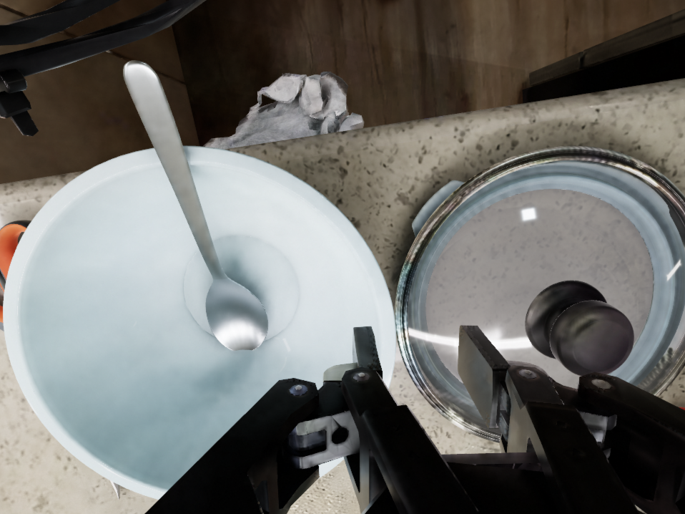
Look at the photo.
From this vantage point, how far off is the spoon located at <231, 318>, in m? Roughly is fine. 0.27 meters
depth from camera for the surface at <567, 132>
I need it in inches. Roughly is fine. 10 inches
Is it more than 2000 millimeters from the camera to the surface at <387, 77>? no
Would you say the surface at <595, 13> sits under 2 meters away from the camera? yes
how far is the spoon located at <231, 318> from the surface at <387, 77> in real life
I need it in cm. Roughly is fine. 93 centimeters
